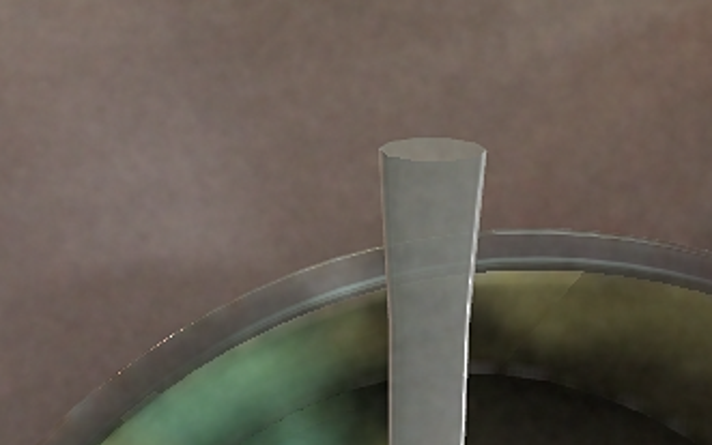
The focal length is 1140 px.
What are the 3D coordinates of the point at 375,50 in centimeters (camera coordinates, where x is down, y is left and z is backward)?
(-3.1, -0.3, -20.1)

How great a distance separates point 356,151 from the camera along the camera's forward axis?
196 millimetres

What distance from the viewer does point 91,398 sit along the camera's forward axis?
11.2cm

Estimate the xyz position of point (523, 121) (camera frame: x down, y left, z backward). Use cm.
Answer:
(-1.8, -2.9, -19.9)

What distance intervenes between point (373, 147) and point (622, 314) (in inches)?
2.95

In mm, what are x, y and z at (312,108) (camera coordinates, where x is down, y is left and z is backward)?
(-20, 8, -198)

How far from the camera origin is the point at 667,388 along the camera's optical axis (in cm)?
15.6

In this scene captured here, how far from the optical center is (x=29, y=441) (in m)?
0.18

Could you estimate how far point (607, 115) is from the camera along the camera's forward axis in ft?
0.65

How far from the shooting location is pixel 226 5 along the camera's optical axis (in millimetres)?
203

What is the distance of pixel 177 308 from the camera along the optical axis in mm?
188

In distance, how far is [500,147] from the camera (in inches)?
7.76

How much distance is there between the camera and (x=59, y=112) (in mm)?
197
